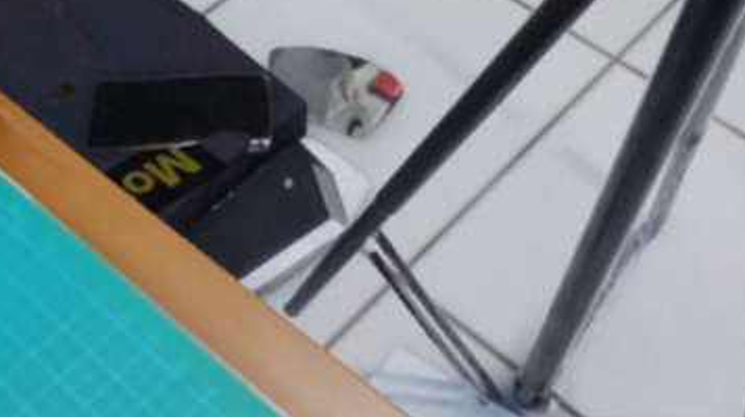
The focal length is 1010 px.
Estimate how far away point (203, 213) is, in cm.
76.4
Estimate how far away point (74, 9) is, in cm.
83.0
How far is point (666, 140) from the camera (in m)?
0.46
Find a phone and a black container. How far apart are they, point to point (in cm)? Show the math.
Phone: pixel (163, 124), depth ≈ 76.2 cm
Black container: pixel (268, 211), depth ≈ 75.8 cm
Offset in the image plane ≈ 10.3 cm
Depth offset = 76.2 - 75.8 = 0.4 cm
Total distance = √(offset in the image plane² + depth offset²) = √(10.3² + 0.4²) = 10.3 cm
